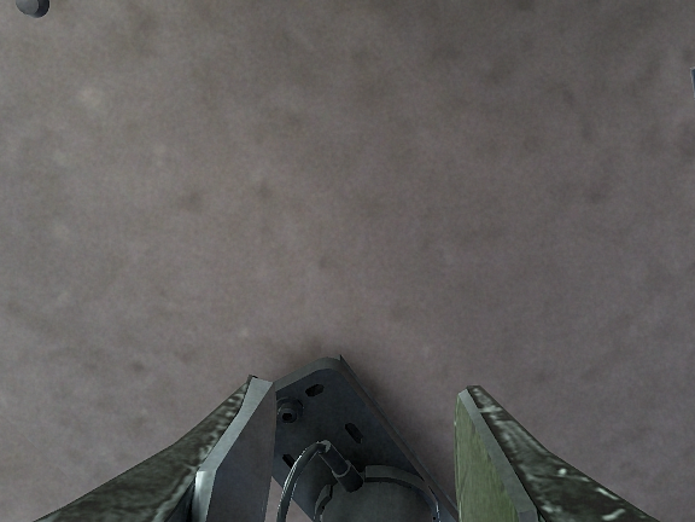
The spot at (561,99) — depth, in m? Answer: 0.336 m
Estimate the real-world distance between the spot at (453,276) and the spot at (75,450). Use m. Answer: 0.240 m
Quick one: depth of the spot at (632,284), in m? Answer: 0.380 m
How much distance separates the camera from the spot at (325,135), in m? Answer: 0.347 m
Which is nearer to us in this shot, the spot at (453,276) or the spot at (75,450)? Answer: the spot at (453,276)
